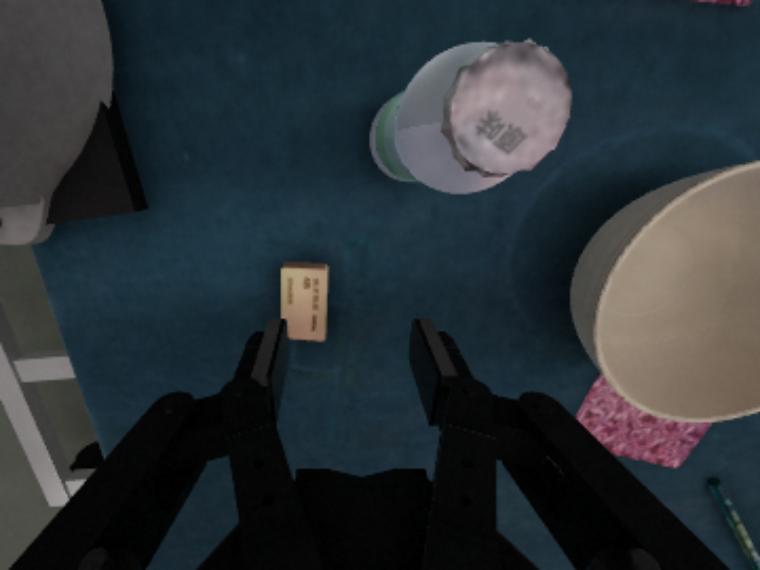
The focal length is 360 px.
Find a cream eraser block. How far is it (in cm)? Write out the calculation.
Pixel: (294, 294)
Opposite edges: (304, 262), (304, 339)
Span in pixels = 339 − 262 = 77 px
Real span ≈ 4.4 cm
Depth = focal length × real span / span in pixels = 360 × 4.4 / 77 = 20.6 cm
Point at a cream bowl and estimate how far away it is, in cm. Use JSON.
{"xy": [695, 298], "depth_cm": 19.7}
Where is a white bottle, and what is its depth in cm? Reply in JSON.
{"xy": [501, 112], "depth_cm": 7.7}
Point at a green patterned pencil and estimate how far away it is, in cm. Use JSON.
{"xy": [735, 524], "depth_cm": 25.1}
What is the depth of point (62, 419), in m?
1.114
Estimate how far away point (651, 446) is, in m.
0.237
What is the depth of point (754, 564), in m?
0.264
